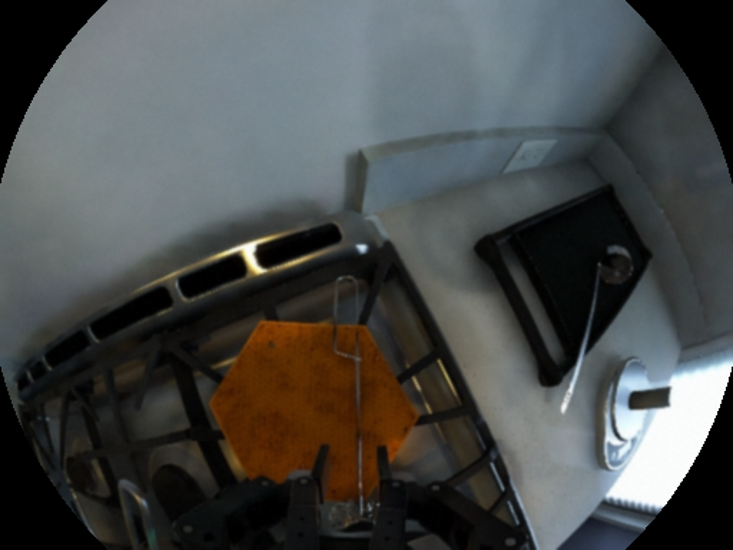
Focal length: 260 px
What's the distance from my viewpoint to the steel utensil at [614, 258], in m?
0.299 meters
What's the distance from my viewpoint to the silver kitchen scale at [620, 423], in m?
0.211 meters
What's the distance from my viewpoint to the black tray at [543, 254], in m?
0.320 meters
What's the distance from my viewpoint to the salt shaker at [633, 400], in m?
0.213 meters
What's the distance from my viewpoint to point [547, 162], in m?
0.421 meters
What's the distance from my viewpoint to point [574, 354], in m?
0.262 meters
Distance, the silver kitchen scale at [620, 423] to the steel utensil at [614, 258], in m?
0.271 meters
